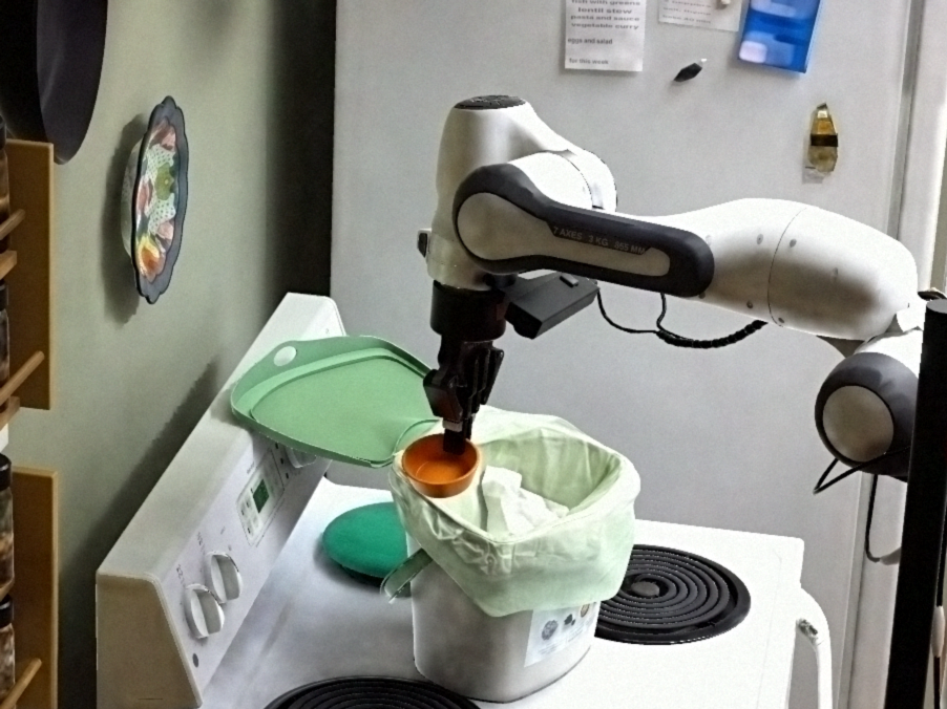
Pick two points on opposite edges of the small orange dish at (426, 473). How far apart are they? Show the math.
Real span: about 7.6 cm
Opposite edges: (402, 457), (474, 474)
Span in the image = sqrt((474 - 402)^2 + (474 - 457)^2) = 74 px
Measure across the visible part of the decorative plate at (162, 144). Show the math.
Real span: about 20.5 cm
Opposite edges: (143, 296), (165, 97)
Span in the image = sqrt((165 - 143)^2 + (296 - 97)^2) = 200 px
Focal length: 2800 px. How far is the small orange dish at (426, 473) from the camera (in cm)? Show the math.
Distance = focal length * real span / span in the image = 2800 * 7.6 / 74 = 287.6 cm
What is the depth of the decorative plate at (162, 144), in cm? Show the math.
Distance = focal length * real span / span in the image = 2800 * 20.5 / 200 = 287.0 cm
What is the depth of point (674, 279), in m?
2.471
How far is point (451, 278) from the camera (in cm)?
266.9
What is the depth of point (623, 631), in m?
3.078
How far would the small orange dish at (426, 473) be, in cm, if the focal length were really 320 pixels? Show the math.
Distance = focal length * real span / span in the image = 320 * 7.6 / 74 = 32.9 cm
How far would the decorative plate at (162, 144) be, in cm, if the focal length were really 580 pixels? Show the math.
Distance = focal length * real span / span in the image = 580 * 20.5 / 200 = 59.5 cm
